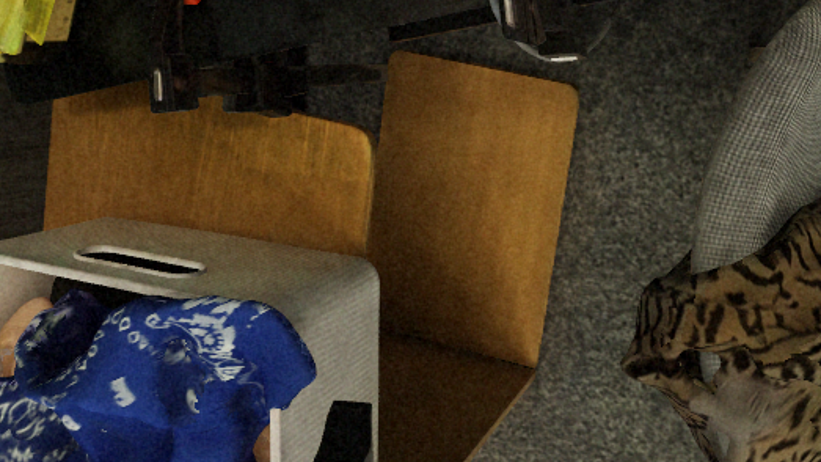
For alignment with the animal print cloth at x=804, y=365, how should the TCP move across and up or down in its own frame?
Right: 14.0 centimeters, down: 7.6 centimeters.

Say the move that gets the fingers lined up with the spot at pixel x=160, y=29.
Left: 19.9 centimeters, up: 8.0 centimeters.

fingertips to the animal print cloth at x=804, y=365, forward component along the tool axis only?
22.4 centimeters.

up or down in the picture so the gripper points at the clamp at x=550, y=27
Up.

